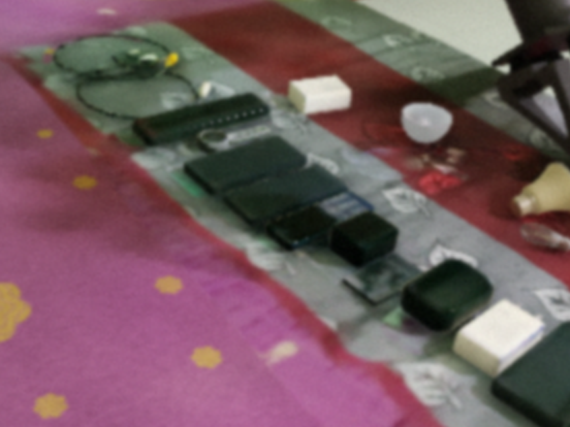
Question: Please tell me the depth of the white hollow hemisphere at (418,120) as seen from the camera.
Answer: 1.153 m.

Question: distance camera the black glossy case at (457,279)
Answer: 0.866 m.

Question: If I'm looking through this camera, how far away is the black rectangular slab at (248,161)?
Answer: 1.030 m.

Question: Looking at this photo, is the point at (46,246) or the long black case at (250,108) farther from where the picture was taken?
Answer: The long black case at (250,108).

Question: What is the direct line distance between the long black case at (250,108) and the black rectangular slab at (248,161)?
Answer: 0.119 m.

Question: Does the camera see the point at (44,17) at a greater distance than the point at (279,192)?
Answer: Yep.

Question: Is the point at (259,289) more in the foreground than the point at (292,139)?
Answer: Yep.

